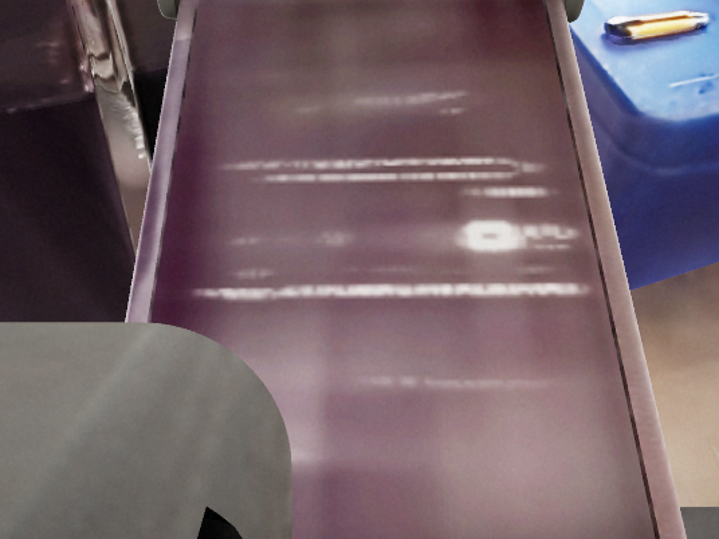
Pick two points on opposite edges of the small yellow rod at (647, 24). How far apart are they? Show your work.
Physical span: about 16.0 cm
Edge pixels: (605, 28), (710, 19)
Apparent span = sqrt((710 - 605)^2 + (28 - 19)^2) = 105 px
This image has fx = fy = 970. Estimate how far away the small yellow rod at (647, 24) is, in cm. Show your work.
Depth = focal length * physical span / apparent span = 970 * 16.0 / 105 = 147.8 cm
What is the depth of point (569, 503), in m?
0.13
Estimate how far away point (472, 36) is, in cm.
19.7
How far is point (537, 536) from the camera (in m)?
0.13
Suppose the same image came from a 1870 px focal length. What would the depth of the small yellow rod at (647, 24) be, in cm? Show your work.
Depth = focal length * physical span / apparent span = 1870 * 16.0 / 105 = 285.0 cm
